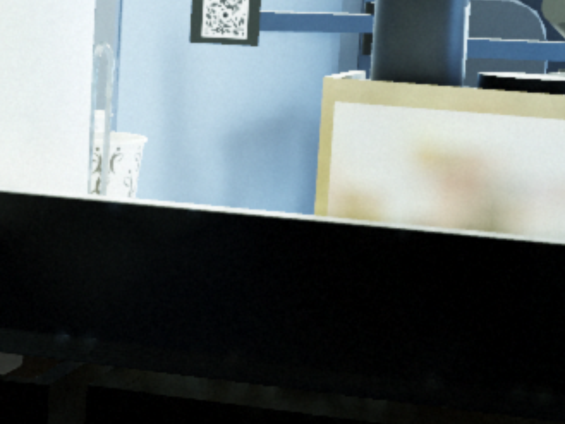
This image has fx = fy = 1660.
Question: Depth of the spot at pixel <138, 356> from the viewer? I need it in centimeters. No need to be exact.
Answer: 121 cm

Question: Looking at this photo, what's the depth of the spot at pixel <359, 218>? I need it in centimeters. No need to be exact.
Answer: 120 cm

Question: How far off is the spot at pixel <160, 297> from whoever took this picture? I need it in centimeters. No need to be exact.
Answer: 121 cm

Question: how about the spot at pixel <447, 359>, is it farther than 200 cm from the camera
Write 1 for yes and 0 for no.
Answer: 0

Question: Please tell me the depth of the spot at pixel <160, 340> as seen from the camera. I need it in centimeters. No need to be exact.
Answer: 121 cm

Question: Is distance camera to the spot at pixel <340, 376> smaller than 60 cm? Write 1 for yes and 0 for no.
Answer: 0

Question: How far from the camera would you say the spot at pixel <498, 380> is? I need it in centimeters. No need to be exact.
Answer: 116 cm

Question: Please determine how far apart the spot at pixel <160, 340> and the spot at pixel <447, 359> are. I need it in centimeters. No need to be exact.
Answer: 21 cm

